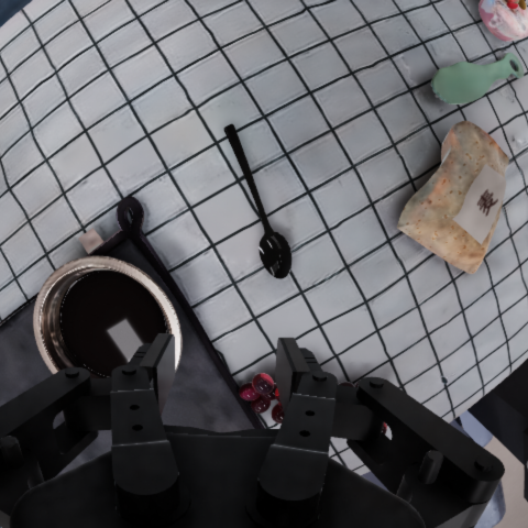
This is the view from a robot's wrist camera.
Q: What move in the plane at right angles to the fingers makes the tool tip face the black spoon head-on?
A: Right by 40 millimeters, up by 26 millimeters
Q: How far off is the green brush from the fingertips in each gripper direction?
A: Right by 234 millimeters, up by 200 millimeters, forward by 140 millimeters
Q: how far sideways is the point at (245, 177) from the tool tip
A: Right by 14 millimeters
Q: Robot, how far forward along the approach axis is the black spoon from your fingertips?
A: 158 millimeters
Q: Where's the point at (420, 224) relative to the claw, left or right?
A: Right
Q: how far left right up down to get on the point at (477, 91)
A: Right by 245 millimeters, up by 192 millimeters
